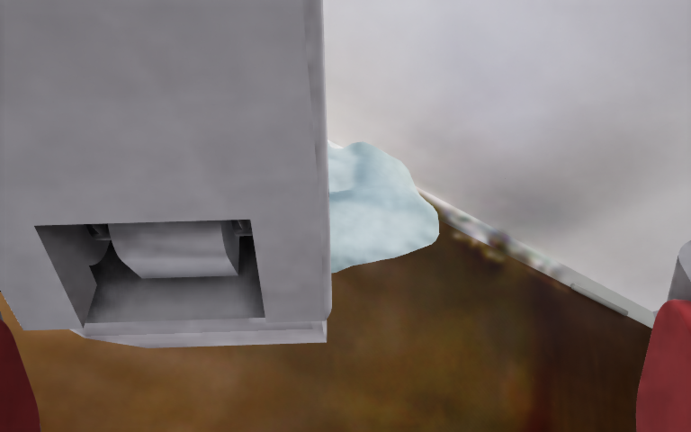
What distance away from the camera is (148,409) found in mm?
514

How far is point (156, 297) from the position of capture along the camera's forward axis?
8.4cm

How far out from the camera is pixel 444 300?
30.09 inches

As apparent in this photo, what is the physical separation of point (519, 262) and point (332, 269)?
2.577 feet

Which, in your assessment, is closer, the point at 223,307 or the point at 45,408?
the point at 223,307

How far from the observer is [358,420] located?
62.8 cm

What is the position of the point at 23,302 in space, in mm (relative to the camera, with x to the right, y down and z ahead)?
(-36, 10, 73)

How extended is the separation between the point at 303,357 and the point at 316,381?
0.082ft

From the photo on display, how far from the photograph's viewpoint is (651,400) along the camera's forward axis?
0.333 feet

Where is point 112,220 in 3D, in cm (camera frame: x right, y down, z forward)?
(-2.3, 0.0, 6.4)

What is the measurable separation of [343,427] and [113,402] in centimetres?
21.7

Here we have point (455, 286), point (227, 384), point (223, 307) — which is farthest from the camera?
point (455, 286)

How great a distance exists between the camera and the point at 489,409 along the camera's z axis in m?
0.740

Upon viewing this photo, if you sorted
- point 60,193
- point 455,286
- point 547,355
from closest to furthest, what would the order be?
point 60,193
point 455,286
point 547,355

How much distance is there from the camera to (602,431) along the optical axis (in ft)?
2.780

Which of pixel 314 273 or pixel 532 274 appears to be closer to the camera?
pixel 314 273

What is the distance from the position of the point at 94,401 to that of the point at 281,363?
0.557 ft

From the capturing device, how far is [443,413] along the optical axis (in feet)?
2.283

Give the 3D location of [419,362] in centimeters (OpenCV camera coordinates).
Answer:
(8.0, 15.8, 70.4)

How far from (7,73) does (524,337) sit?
2.722 ft

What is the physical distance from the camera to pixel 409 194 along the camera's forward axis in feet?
0.477

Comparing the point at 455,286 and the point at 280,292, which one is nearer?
the point at 280,292
